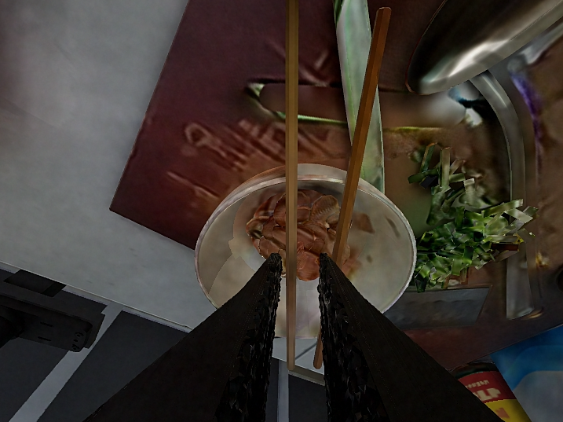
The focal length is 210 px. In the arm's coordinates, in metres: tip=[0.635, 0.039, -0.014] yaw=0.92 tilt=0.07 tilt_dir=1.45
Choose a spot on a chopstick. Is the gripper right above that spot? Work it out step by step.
Chopstick: pixel (289, 124)
Where the gripper would land: (295, 208)
Gap right in the picture ≈ -0.004 m
Gap up in the picture ≈ 0.060 m
Picture right, in the arm's axes = (cos(yaw), sin(yaw)) = (cos(0.92), sin(0.92)) = (0.606, 0.796)
Picture up, in the arm's axes = (-sin(yaw), cos(yaw)) = (-0.796, 0.606)
Move = gap right × picture right + gap up × picture up = -0.004 × (0.606, 0.796) + 0.060 × (-0.796, 0.606) = (-0.050, 0.033) m
Goal = tip + move = (0.635, 0.039) + (-0.050, 0.033) = (0.585, 0.072) m
Length of the move = √((-0.050)² + 0.033²) = 0.060 m
Lined up (within 0.02 m)? 0.060 ≥ 0.02, so no
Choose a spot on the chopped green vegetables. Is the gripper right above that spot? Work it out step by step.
Chopped green vegetables: pixel (434, 255)
Where the gripper would land: (295, 208)
Gap right in the picture ≈ 0.127 m
Gap up in the picture ≈ -0.055 m
Picture right, in the arm's axes = (cos(yaw), sin(yaw)) = (cos(0.92), sin(0.92)) = (0.606, 0.796)
Picture up, in the arm's axes = (-sin(yaw), cos(yaw)) = (-0.796, 0.606)
Move = gap right × picture right + gap up × picture up = 0.127 × (0.606, 0.796) + (-0.055) × (-0.796, 0.606) = (0.121, 0.068) m
Goal = tip + move = (0.635, 0.039) + (0.121, 0.068) = (0.756, 0.107) m
Length of the move = √(0.121² + 0.068²) = 0.139 m
Lined up (within 0.02 m)? 0.139 ≥ 0.02, so no
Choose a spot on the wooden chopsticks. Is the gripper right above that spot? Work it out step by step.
Wooden chopsticks: pixel (359, 141)
Where the gripper would land: (295, 208)
Gap right in the picture ≈ 0.025 m
Gap up in the picture ≈ 0.053 m
Picture right, in the arm's axes = (cos(yaw), sin(yaw)) = (cos(0.92), sin(0.92)) = (0.606, 0.796)
Picture up, in the arm's axes = (-sin(yaw), cos(yaw)) = (-0.796, 0.606)
Move = gap right × picture right + gap up × picture up = 0.025 × (0.606, 0.796) + 0.053 × (-0.796, 0.606) = (-0.027, 0.052) m
Goal = tip + move = (0.635, 0.039) + (-0.027, 0.052) = (0.608, 0.091) m
Length of the move = √((-0.027)² + 0.052²) = 0.059 m
Lined up (within 0.02 m)? 0.059 ≥ 0.02, so no
